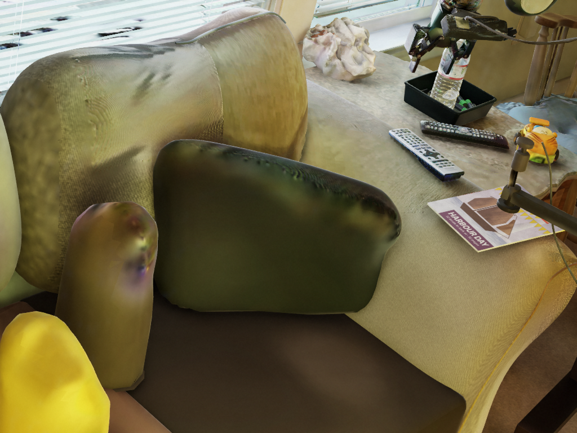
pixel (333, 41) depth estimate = 3.0 m
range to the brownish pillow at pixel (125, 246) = 2.0 m
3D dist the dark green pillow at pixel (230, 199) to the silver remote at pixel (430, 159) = 0.5 m
